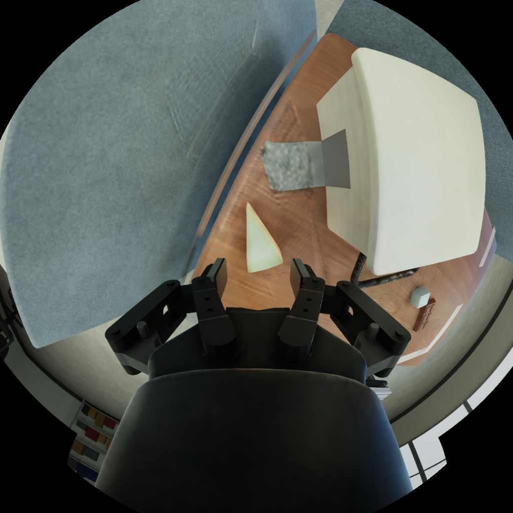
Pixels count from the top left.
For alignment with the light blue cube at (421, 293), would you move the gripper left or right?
Right.
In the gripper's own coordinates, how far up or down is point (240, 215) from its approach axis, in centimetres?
Up: 4cm.
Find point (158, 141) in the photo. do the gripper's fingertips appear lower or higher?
Lower.
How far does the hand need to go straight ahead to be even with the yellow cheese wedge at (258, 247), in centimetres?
2cm.
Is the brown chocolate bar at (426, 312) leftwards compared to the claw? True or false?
False.
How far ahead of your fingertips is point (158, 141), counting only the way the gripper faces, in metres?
0.03m.
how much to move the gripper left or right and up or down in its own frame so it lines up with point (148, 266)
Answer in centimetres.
Left: 15cm, down: 3cm.
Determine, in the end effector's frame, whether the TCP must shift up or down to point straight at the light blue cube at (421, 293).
Down.
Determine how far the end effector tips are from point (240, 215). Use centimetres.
7cm.
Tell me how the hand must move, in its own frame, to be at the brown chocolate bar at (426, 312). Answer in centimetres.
Right: 30cm, down: 11cm, forward: 5cm.
